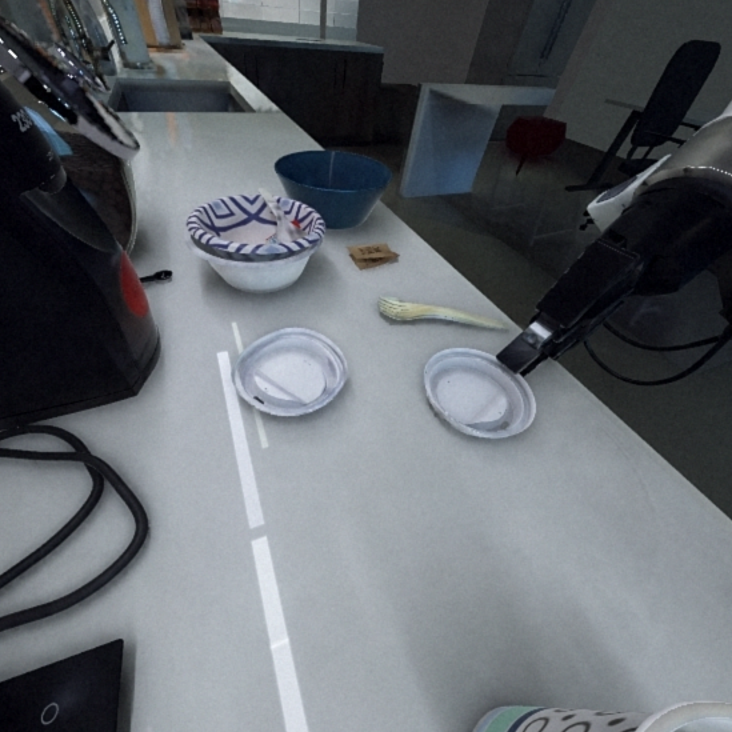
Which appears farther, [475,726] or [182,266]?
[182,266]

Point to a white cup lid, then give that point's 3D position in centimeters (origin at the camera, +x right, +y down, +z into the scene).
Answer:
(475,392), at (9.2, 2.4, 29.6)

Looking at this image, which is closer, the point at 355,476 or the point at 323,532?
the point at 323,532

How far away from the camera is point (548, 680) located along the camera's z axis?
0.579 ft

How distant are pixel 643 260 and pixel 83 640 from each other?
16.63 inches

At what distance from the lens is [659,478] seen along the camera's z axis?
27.4 centimetres

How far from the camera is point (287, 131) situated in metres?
0.802

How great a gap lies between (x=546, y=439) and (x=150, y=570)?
0.300 m

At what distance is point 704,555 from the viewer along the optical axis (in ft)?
0.784

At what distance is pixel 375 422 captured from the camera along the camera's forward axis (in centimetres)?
26.0

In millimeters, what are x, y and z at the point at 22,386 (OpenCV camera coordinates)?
(-233, 13, 177)

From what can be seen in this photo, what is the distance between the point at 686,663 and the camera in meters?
0.196

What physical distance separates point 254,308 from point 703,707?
350 mm

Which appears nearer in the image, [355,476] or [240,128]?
[355,476]

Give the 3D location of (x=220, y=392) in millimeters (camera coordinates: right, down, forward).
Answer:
(-130, 23, 250)

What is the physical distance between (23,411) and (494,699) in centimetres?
33.9

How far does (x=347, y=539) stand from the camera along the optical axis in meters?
0.199

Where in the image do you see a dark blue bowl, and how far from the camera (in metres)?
(351, 203), 0.423 metres

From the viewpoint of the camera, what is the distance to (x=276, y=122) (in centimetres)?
85.4
